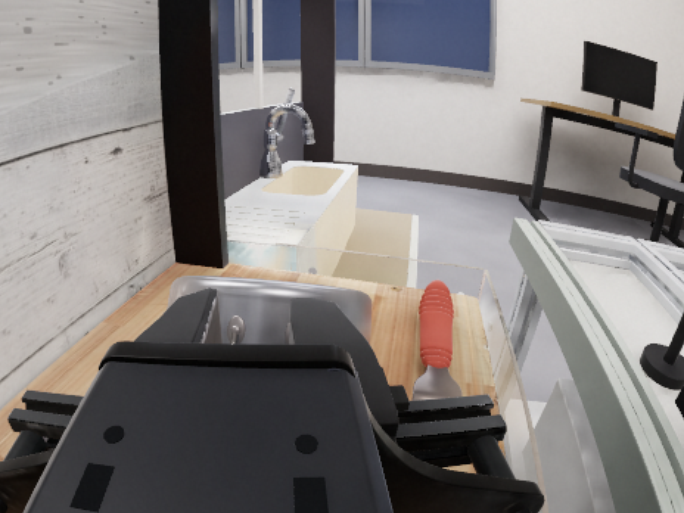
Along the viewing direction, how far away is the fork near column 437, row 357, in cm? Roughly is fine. 21 cm
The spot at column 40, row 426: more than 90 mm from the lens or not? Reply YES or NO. NO
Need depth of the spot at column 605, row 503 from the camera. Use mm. 309 mm
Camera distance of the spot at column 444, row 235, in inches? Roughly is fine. 77 in
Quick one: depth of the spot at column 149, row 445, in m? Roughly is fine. 0.03 m
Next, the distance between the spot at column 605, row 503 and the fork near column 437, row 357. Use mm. 312 mm
